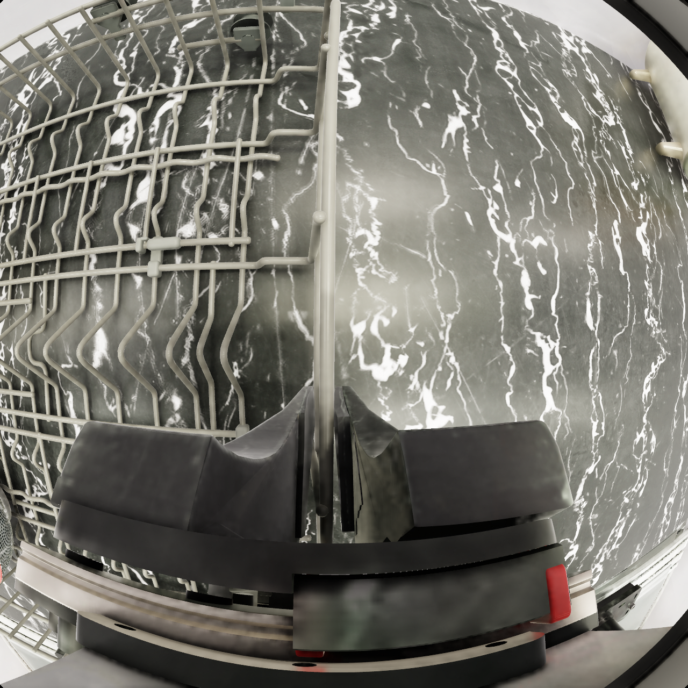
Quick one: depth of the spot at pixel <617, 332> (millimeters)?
about 230 millimeters
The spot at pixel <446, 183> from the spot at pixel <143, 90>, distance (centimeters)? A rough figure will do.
about 25 centimeters
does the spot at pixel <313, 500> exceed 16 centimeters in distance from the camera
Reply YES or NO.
YES
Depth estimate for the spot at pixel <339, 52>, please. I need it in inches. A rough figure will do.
about 8 inches
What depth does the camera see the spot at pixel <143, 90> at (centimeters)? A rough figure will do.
about 18 centimeters
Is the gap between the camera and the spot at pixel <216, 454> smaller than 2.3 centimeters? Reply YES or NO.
NO
